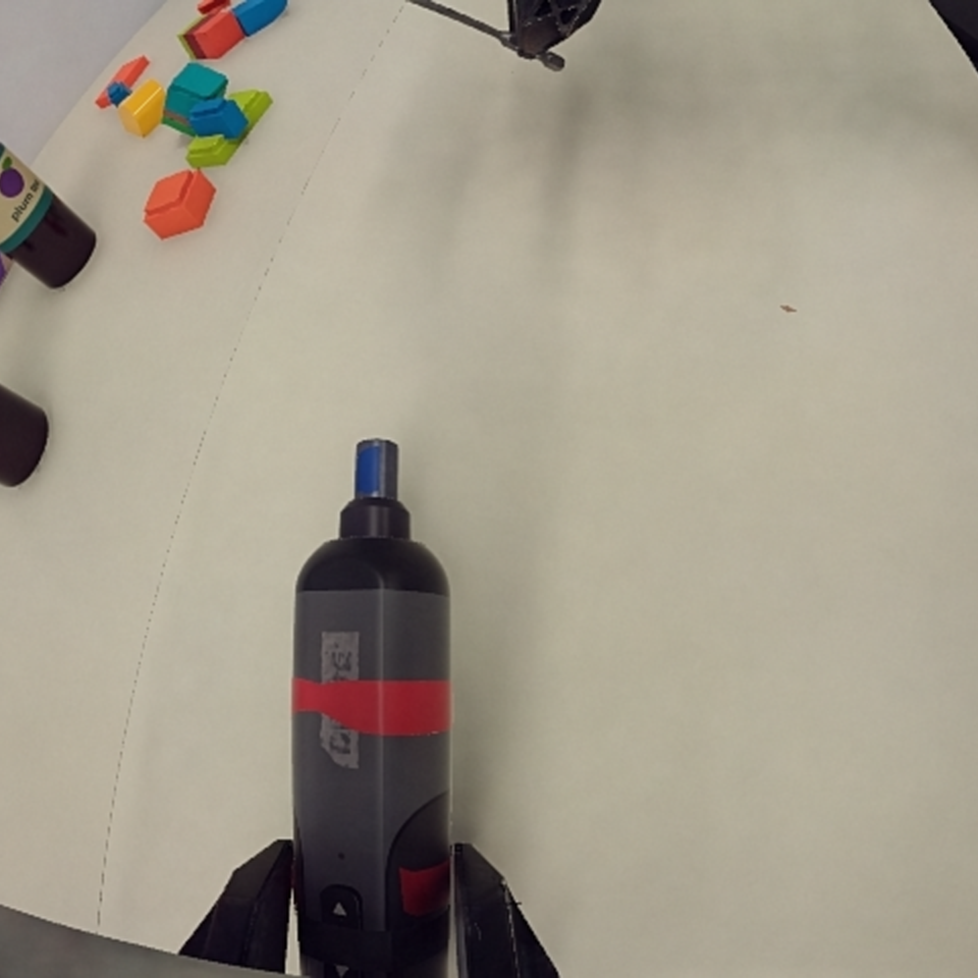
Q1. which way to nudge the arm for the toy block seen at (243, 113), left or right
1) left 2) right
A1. 1)

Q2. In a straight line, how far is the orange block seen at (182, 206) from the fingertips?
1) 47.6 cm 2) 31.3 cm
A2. 2)

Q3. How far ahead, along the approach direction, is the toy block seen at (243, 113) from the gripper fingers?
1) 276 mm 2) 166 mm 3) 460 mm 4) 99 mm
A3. 1)

